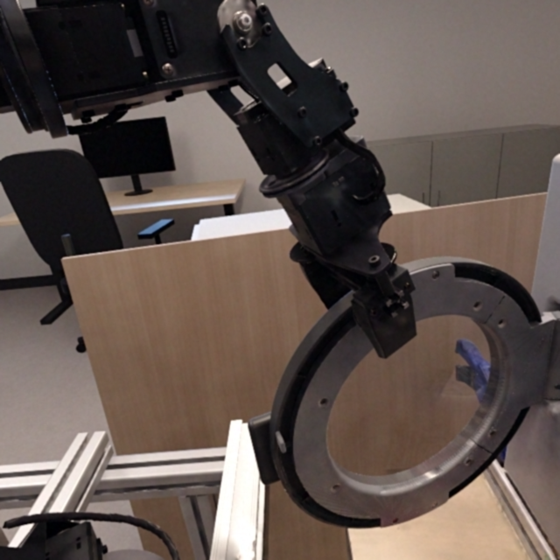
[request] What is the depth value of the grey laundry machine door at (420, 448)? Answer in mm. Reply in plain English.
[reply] In camera coordinates, the grey laundry machine door at (420, 448) has a depth of 317 millimetres.
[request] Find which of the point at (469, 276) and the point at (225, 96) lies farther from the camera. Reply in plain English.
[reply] Comparing the point at (469, 276) with the point at (225, 96), the object at greater depth is the point at (469, 276).
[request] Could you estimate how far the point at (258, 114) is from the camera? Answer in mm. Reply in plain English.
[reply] The point at (258, 114) appears at a camera distance of 173 millimetres.
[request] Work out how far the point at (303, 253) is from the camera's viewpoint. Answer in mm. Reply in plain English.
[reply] Seen from the camera, the point at (303, 253) lies at a depth of 238 millimetres.
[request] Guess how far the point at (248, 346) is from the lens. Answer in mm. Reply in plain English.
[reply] The point at (248, 346) is at a depth of 814 millimetres.
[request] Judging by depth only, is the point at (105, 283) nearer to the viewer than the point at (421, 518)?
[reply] no
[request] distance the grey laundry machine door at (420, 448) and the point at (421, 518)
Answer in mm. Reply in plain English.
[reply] The direct distance between the grey laundry machine door at (420, 448) and the point at (421, 518) works out to 180 millimetres.
